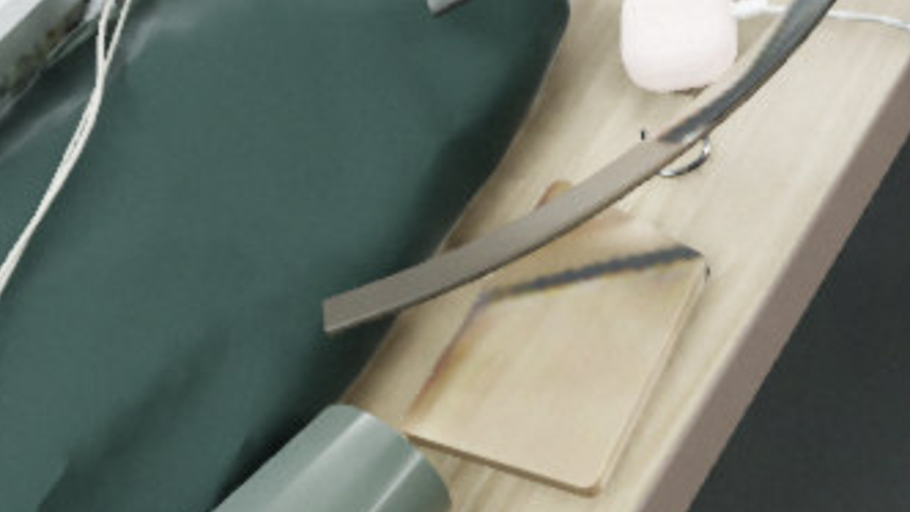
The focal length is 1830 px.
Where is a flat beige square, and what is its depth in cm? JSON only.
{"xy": [555, 321], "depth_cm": 67.7}
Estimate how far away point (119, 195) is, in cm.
68.2
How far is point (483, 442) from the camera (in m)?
0.651
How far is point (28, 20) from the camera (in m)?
0.770
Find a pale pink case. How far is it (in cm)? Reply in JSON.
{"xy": [675, 17], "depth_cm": 73.9}
